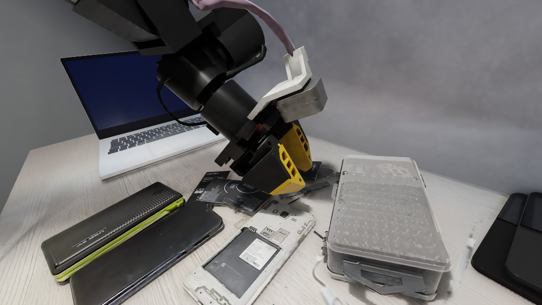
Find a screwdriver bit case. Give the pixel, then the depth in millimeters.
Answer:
[380,232], 174 millimeters

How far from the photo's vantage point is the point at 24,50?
119.7 centimetres

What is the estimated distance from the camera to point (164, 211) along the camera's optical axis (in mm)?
309

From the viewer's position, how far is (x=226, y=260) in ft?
0.77

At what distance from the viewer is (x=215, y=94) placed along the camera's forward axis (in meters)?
0.23

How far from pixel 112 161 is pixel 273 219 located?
410 millimetres

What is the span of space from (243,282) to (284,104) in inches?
6.89

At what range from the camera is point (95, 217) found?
300 millimetres

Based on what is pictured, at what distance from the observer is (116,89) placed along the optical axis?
673 millimetres

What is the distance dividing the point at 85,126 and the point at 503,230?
5.997ft

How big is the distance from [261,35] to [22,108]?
1.60 meters

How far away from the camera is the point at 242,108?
0.24 m

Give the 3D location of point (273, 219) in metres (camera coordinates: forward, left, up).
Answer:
(0.271, -0.004, -0.086)

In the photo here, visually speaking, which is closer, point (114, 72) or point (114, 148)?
point (114, 148)

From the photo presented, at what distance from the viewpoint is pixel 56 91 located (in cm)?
129.8

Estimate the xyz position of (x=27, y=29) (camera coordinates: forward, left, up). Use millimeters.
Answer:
(1187, 1184, 596)

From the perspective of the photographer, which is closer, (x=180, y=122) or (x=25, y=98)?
(x=180, y=122)

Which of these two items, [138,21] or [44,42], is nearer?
[138,21]

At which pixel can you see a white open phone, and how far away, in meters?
(270,246), 0.241 meters
